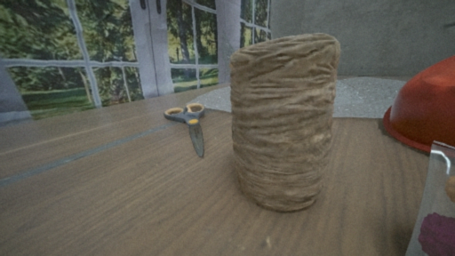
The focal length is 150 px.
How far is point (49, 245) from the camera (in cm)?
9.6
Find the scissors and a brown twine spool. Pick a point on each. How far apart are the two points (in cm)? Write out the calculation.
Scissors: at (186, 115), depth: about 28.4 cm
Brown twine spool: at (299, 92), depth: about 7.5 cm
Offset in the image plane: about 11.1 cm
Depth offset = 28.4 - 7.5 = 20.9 cm
Total distance = sqrt(offset in the image plane^2 + depth offset^2) = sqrt(11.1^2 + 20.9^2) = 23.7 cm
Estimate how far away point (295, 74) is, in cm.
7.1
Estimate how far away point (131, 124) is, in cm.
28.3
